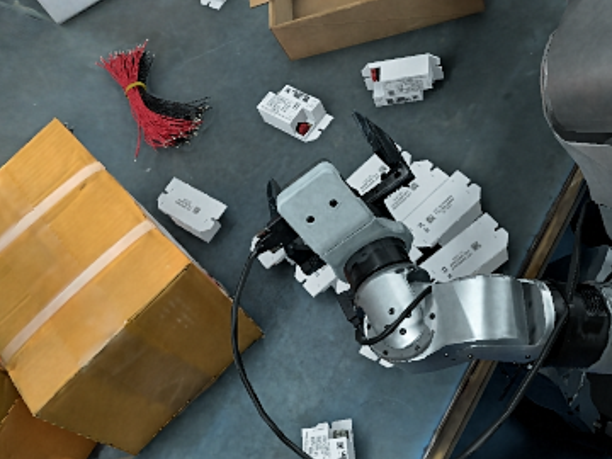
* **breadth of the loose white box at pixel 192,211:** 4 cm
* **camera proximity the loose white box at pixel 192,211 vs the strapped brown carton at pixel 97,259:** the strapped brown carton
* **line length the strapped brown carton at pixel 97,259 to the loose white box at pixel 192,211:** 18 cm
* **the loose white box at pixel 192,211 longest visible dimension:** 7 cm
